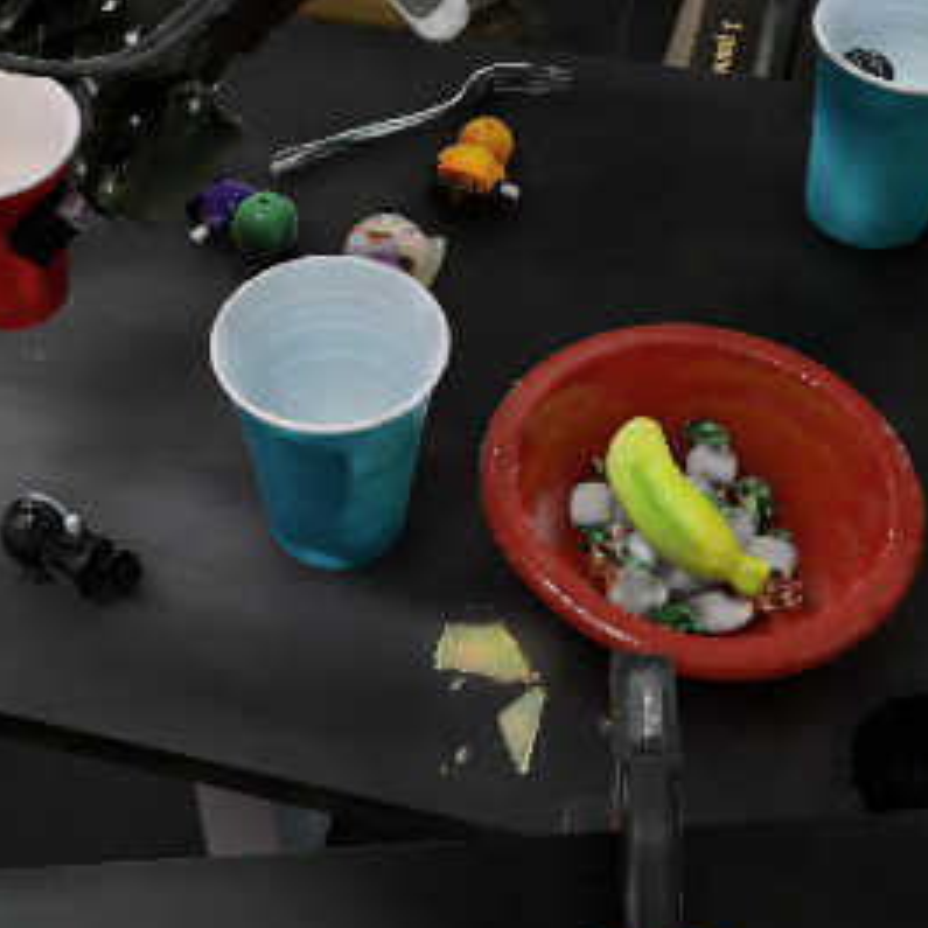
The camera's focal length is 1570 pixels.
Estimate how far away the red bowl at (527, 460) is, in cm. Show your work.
True span ≈ 18.0 cm
Opposite edges: (490, 421), (913, 577)
Apparent span = √((913 - 490)² + (577 - 421)²) = 451 px
Depth = focal length × true span / apparent span = 1570 × 18.0 / 451 = 62.7 cm
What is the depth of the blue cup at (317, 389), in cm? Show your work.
True span ≈ 13.3 cm
Opposite edges: (276, 540), (354, 256)
Apparent span = √((354 - 276)² + (540 - 256)²) = 295 px
Depth = focal length × true span / apparent span = 1570 × 13.3 / 295 = 70.8 cm
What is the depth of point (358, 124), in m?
0.907
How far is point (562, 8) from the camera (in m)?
2.195
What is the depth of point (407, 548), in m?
0.701
